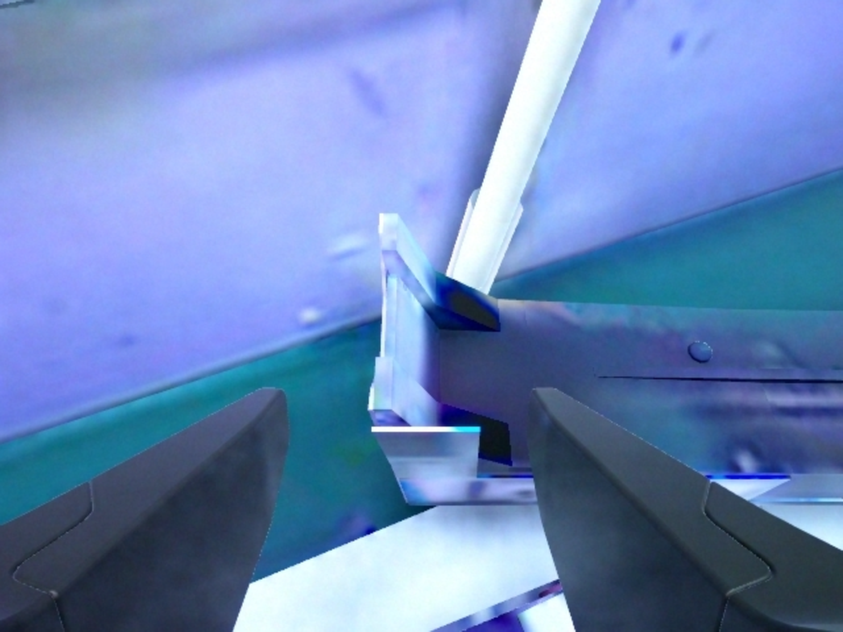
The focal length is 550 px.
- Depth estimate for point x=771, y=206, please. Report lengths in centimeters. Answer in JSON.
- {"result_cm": 20.3}
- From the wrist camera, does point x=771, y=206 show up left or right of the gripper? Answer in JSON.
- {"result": "right"}
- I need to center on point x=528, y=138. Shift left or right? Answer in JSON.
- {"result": "right"}
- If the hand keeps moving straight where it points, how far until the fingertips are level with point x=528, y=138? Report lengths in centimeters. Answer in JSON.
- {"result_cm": 4.3}
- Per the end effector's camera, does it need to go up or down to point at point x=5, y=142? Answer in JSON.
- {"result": "up"}
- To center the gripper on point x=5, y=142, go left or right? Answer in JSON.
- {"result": "left"}
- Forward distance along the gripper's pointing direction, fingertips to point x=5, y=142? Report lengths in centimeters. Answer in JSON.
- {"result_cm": 2.6}
